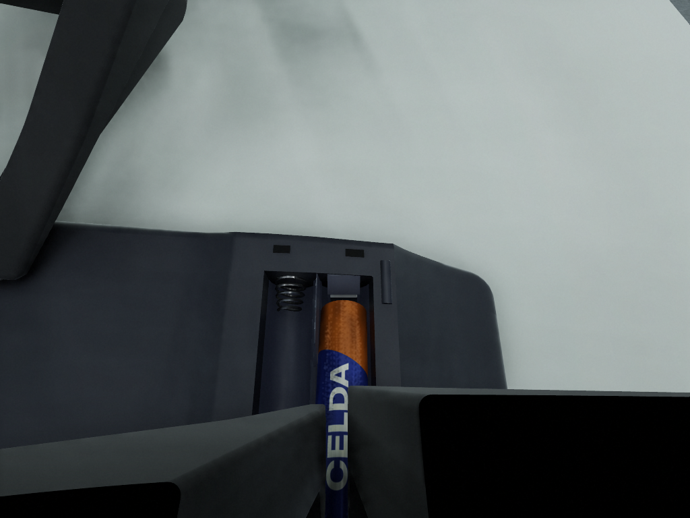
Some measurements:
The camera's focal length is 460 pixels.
range to the point at (127, 83): 10 cm.
the point at (353, 407) camera depth: 5 cm.
the point at (244, 396) depth value: 9 cm.
nearer item, the point at (286, 347) vs the point at (104, 450): The point at (104, 450).
